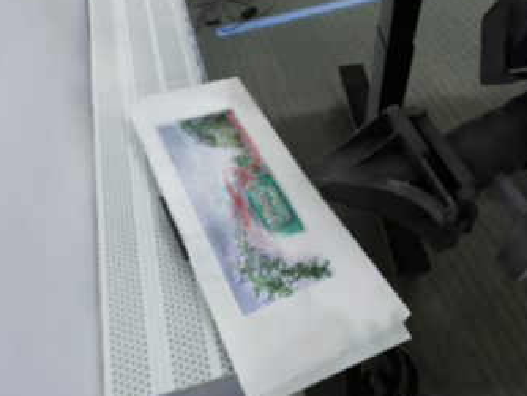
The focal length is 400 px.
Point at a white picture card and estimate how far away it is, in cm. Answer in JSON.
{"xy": [310, 308], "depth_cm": 28.9}
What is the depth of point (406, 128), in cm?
30.4
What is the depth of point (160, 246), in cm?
32.0
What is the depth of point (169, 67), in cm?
44.3
